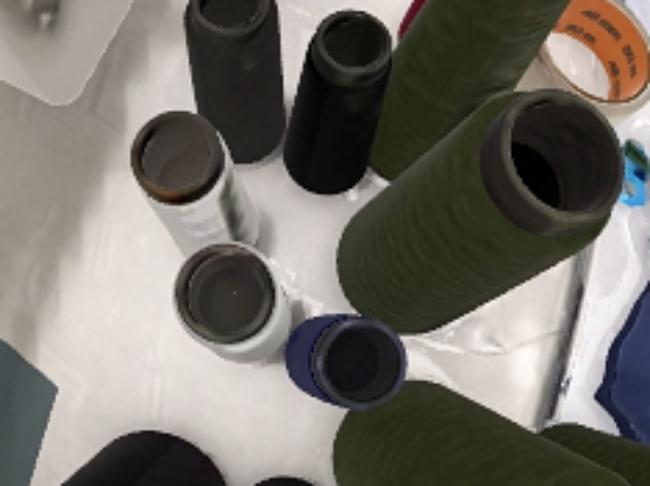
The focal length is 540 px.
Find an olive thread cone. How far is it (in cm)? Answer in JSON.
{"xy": [501, 234], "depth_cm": 12.9}
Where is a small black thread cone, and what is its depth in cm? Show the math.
Pixel: (340, 140)
Edges: (297, 92), (380, 113)
Apparent size = √((380 − 297)² + (113 − 92)²) = 86 px
Real size ≈ 3.4 cm
Depth = focal length × real size ÷ apparent size = 540 × 3.4 ÷ 86 = 21.3 cm
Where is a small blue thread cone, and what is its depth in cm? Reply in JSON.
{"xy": [331, 373], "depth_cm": 18.4}
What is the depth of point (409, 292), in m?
0.20
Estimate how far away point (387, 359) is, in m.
0.18
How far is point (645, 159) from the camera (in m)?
0.37
